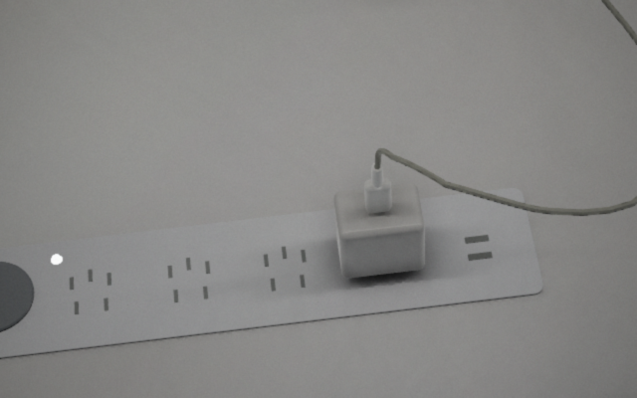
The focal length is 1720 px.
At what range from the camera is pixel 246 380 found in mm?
716

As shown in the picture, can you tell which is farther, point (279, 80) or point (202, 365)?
point (279, 80)

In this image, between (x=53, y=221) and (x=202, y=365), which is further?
(x=53, y=221)

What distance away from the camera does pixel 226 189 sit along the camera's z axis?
0.775 metres

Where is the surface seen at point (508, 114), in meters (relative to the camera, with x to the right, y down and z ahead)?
(0.087, -0.039, 0.792)

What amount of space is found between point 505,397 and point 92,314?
0.588ft

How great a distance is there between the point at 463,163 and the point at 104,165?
16.4 cm

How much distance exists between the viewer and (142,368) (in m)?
0.722

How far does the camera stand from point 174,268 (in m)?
0.749

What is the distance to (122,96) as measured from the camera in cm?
81.0

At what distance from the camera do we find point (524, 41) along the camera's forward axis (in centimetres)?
81.8

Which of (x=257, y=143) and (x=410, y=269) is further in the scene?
(x=257, y=143)

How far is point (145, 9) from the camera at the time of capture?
2.764 ft

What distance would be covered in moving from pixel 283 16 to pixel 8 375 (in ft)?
0.747

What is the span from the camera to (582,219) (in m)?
0.755

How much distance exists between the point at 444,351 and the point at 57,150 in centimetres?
20.7

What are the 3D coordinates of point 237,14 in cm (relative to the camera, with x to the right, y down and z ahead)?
(-3.9, -9.0, 83.7)
